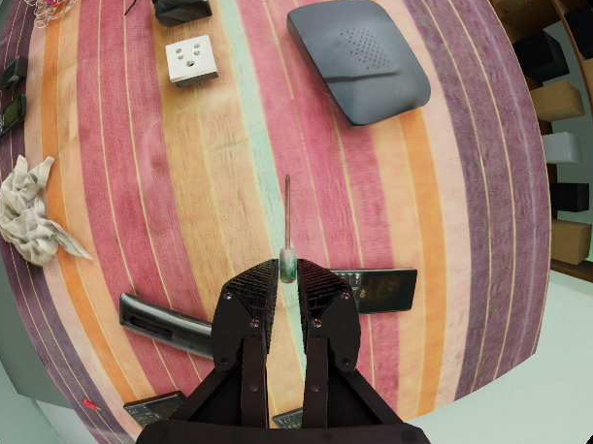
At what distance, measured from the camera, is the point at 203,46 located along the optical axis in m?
0.20

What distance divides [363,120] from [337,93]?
0.04 metres

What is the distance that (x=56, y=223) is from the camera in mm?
223

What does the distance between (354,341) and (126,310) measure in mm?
258

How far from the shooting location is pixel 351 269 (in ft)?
0.88

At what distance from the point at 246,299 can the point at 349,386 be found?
0.07 metres

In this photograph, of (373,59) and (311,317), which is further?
(373,59)

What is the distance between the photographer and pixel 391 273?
0.27 m

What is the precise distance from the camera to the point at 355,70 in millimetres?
222

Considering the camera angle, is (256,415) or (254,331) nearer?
(256,415)

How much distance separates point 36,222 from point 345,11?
1.535ft

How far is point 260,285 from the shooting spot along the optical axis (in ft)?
0.44

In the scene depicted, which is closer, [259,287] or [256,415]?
[256,415]

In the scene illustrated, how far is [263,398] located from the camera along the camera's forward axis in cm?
7.2

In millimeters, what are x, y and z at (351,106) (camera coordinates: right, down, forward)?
(54, -112, 225)

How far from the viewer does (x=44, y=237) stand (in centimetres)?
21.7

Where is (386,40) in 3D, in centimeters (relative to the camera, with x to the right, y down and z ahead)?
(10.3, -20.6, 22.4)
